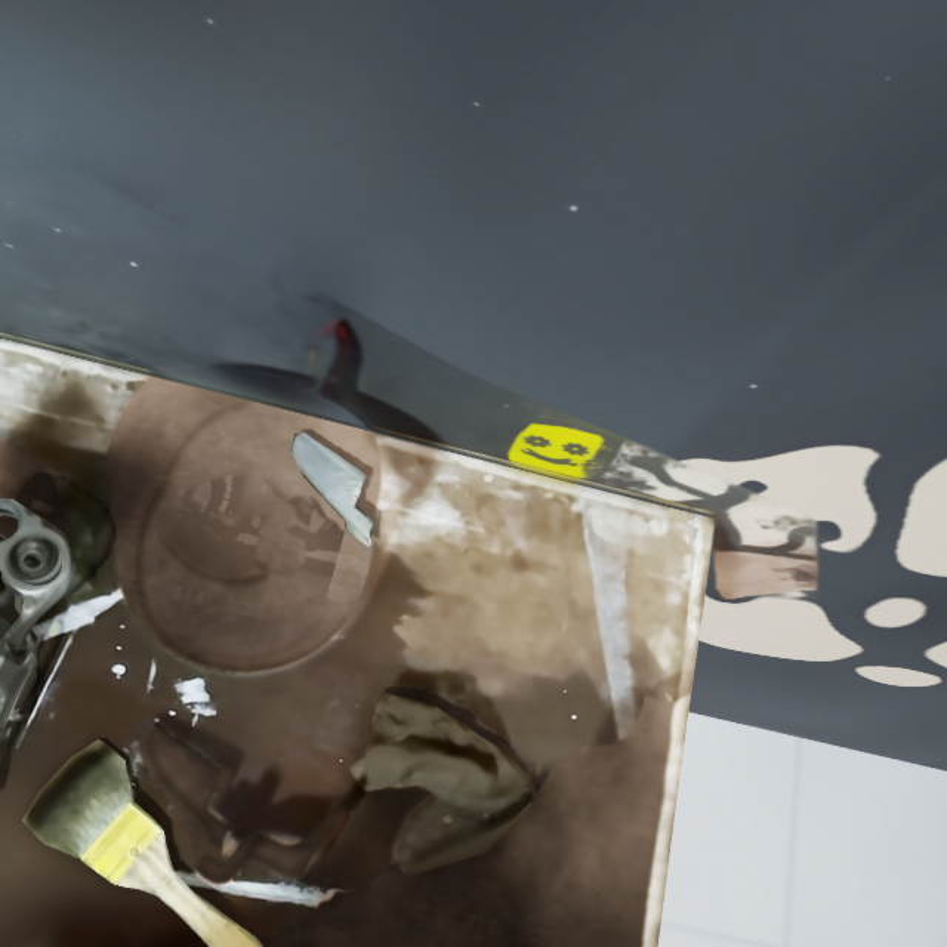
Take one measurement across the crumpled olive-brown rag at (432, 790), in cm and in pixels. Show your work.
Real size ≈ 12.1 cm
Endpoints: (368, 726), (489, 847)
Size in the image = √((489 − 368)² + (847 − 726)²) = 171 px
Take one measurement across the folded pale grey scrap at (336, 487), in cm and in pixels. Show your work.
Real size ≈ 3.6 cm
Endpoints: (322, 498), (359, 469)
Size in the image = √((359 − 322)² + (498 − 469)²) = 47 px
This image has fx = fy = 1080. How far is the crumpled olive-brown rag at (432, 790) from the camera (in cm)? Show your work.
Depth = focal length × real size / size in the image = 1080 × 12.1 / 171 = 76.4 cm
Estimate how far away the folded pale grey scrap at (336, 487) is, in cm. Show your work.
Depth = focal length × real size / size in the image = 1080 × 3.6 / 47 = 82.7 cm
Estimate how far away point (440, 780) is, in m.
0.759
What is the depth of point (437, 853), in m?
0.752
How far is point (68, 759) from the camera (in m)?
0.722
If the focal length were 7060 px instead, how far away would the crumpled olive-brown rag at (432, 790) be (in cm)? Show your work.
Depth = focal length × real size / size in the image = 7060 × 12.1 / 171 = 499.6 cm
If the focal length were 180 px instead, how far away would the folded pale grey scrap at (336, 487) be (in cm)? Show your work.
Depth = focal length × real size / size in the image = 180 × 3.6 / 47 = 13.8 cm
